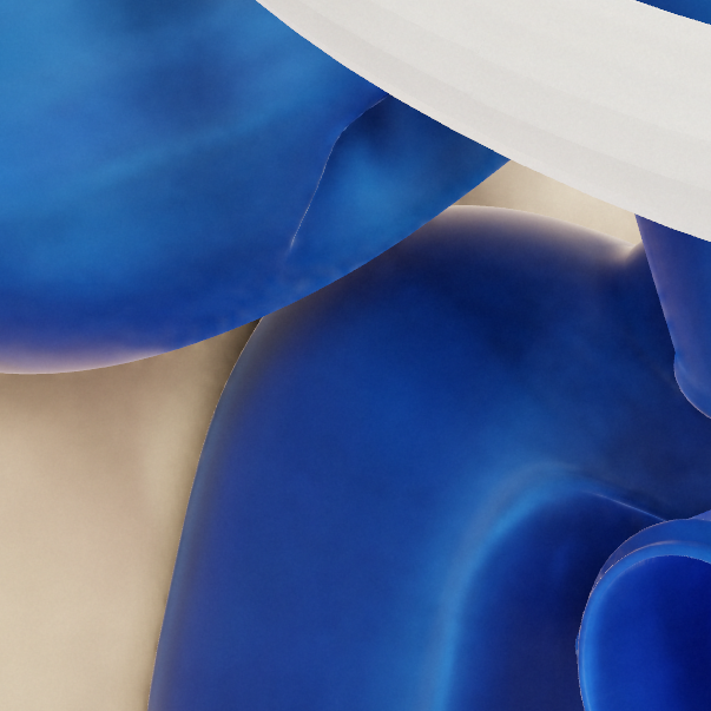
Measured from the camera, the spot at (212, 631) is 0.326 metres away.
Between the spot at (237, 66) and the spot at (627, 488), the one that comes first in depth is the spot at (237, 66).
From the lens, the spot at (132, 650) is about 0.351 metres away.
The distance from the camera to the spot at (30, 633) is 0.332 metres.
The estimated depth of the spot at (25, 489) from the camera is 0.324 metres.
The spot at (270, 501) lies at roughly 0.319 metres from the camera.
distance from the spot at (270, 501) to the spot at (30, 633) is roughly 0.065 metres
